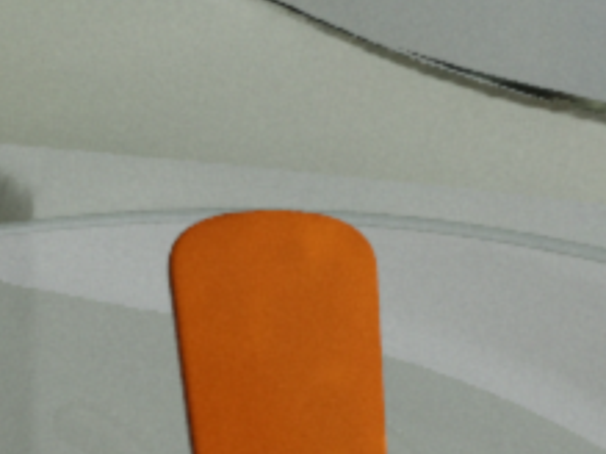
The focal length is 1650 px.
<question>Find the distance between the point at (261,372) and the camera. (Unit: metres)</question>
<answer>0.172 m</answer>
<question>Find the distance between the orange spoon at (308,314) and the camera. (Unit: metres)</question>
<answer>0.176 m</answer>
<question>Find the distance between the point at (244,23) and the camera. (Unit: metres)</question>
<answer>0.276 m</answer>
